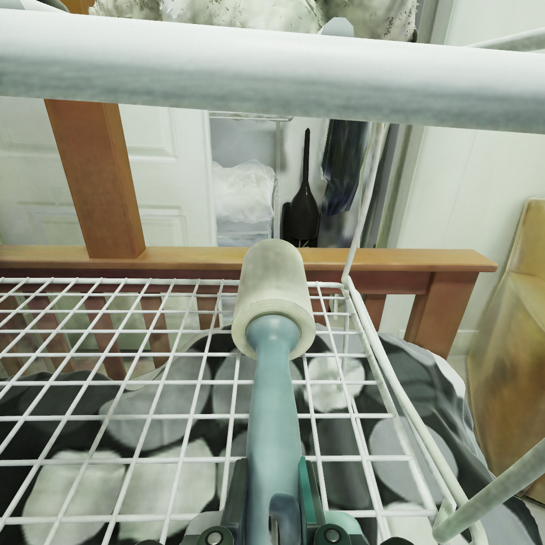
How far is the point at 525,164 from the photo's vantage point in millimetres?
1194

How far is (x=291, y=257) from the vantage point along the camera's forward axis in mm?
262

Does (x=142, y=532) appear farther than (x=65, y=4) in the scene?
No

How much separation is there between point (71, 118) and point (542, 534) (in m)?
1.58

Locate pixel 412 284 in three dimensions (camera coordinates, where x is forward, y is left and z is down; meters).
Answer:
(0.499, -0.238, 0.020)

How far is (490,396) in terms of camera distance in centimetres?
109.7

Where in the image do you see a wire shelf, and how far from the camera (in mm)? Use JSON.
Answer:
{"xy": [501, 90], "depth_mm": 24}

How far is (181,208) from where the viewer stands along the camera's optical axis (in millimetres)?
1237

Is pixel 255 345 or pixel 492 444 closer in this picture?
pixel 255 345

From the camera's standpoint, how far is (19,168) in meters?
1.15

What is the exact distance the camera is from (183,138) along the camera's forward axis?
111.3 cm

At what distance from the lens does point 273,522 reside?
147 millimetres

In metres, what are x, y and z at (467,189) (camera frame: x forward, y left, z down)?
(1.221, -0.811, -0.347)

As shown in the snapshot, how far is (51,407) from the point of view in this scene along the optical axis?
1.106 feet

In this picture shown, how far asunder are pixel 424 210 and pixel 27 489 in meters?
1.39

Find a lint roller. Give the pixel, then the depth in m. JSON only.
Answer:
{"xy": [257, 323], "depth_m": 0.202}

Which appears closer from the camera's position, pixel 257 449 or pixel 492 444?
pixel 257 449

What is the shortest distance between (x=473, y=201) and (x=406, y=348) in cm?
109.8

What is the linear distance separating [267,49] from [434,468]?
0.21 metres
